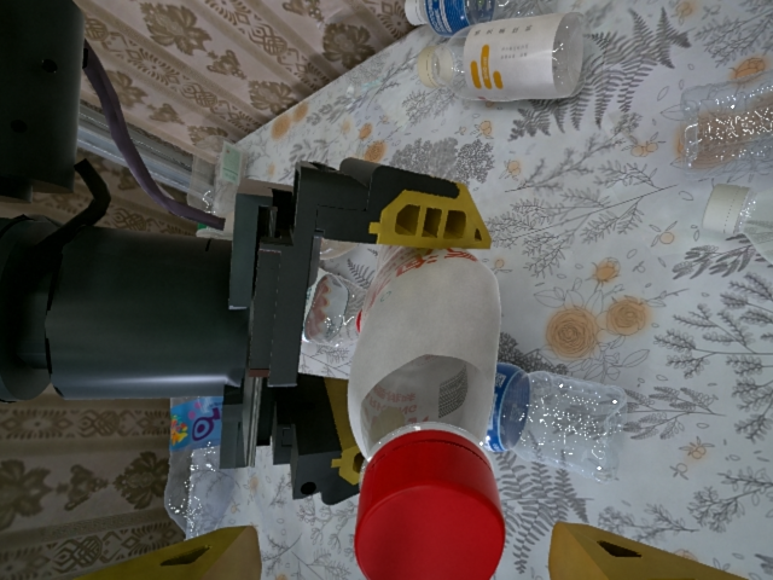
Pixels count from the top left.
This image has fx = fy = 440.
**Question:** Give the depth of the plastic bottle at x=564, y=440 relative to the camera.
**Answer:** 27 centimetres

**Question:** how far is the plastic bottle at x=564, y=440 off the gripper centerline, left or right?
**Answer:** 9 centimetres to the right

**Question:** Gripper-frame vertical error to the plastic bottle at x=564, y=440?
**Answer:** 10 centimetres down

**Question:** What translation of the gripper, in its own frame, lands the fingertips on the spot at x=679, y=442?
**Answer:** 17 centimetres to the right, then 11 centimetres down, then 18 centimetres forward

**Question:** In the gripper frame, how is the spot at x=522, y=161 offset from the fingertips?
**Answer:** 10 centimetres to the right, then 6 centimetres up, then 35 centimetres forward

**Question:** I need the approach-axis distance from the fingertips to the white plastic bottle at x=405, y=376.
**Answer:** 4 centimetres

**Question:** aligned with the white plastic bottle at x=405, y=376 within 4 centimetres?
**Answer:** yes

